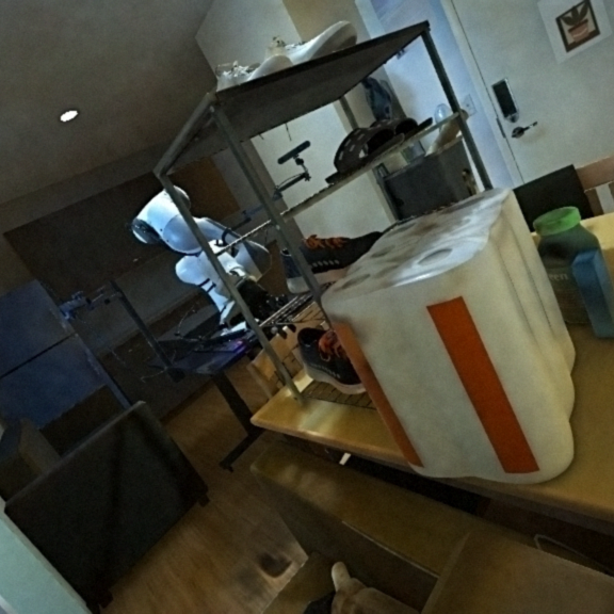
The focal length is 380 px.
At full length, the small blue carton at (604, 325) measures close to 144 mm.
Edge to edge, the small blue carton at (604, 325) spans 48 mm.
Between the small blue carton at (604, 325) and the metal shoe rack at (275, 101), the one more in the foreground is the small blue carton.
